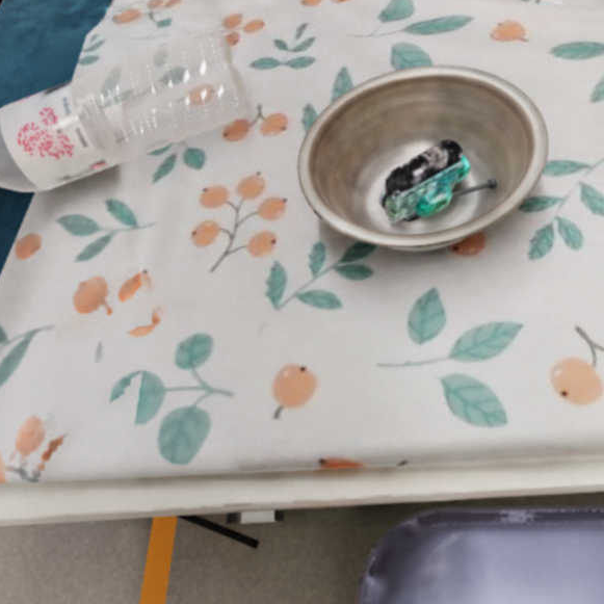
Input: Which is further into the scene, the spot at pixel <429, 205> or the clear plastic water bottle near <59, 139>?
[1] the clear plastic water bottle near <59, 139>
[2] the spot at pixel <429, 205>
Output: [1]
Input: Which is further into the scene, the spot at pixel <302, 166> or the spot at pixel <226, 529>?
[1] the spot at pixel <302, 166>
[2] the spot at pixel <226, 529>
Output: [2]
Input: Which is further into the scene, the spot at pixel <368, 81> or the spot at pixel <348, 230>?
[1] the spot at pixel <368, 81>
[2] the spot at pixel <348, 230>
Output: [1]
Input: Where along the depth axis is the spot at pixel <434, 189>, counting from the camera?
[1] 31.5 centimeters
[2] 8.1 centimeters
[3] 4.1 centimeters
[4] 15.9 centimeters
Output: [1]
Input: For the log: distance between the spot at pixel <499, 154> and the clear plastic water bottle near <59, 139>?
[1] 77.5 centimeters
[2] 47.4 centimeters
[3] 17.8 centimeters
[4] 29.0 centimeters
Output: [4]
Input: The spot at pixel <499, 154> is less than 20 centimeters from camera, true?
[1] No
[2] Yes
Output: [1]
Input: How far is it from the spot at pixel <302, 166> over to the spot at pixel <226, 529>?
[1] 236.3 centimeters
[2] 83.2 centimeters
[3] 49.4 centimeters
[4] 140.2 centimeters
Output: [2]
